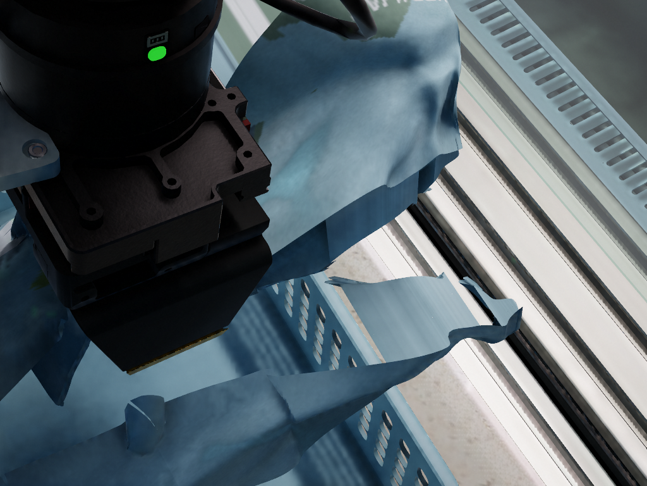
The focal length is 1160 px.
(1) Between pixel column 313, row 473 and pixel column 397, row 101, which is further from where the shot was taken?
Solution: pixel column 313, row 473
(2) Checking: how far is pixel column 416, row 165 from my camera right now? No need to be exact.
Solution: about 14in
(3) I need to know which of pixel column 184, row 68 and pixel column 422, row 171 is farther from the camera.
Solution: pixel column 422, row 171
